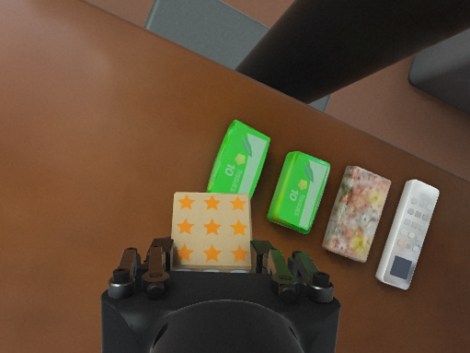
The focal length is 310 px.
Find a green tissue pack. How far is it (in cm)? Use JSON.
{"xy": [297, 202], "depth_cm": 33.2}
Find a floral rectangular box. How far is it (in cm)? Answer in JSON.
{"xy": [339, 237], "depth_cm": 34.8}
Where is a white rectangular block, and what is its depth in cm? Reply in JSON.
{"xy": [417, 212], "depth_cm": 37.4}
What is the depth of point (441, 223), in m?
0.40
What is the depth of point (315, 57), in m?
0.35
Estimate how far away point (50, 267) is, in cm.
29.8
